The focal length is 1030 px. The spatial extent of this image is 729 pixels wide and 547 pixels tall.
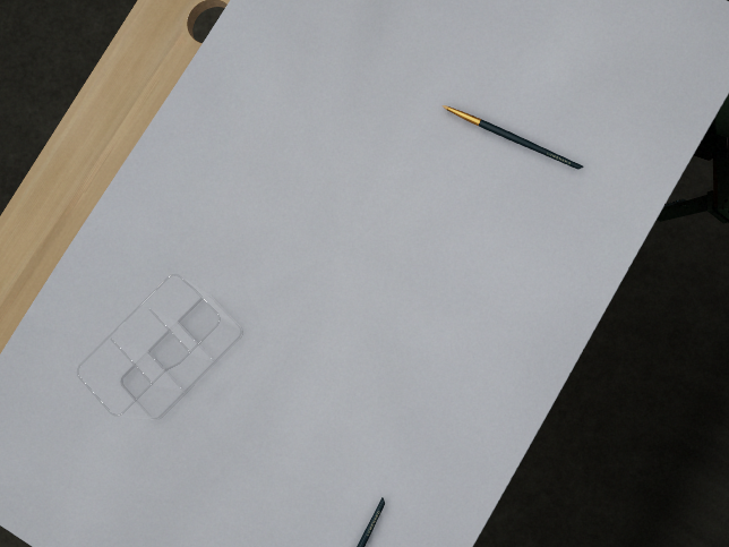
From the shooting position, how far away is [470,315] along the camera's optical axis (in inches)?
38.45

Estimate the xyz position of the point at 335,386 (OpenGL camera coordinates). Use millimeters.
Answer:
(-28, -108, -983)

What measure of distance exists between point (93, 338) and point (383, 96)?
37.8cm

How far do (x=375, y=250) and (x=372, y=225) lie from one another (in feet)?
0.083

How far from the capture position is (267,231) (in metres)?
1.024

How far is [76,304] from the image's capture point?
1.040 meters

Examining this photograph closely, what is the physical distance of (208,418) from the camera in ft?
3.269

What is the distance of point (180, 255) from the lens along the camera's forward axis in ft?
3.391

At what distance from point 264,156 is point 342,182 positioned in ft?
0.283

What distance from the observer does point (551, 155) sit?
3.245 ft

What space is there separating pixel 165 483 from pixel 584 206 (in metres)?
0.481

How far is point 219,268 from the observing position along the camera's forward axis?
1.024m

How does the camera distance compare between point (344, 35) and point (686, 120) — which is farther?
point (344, 35)

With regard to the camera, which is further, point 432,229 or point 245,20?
point 245,20

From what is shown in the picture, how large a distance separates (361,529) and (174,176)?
1.310 feet

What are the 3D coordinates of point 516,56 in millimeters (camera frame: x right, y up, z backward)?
(152, 217, -1020)

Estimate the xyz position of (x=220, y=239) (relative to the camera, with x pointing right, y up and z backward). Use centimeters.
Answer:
(-14.5, 3.4, -103.0)

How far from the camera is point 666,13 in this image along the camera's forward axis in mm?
1004

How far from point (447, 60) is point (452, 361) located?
0.996 feet

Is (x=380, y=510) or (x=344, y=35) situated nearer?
(x=380, y=510)

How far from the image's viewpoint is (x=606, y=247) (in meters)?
0.969
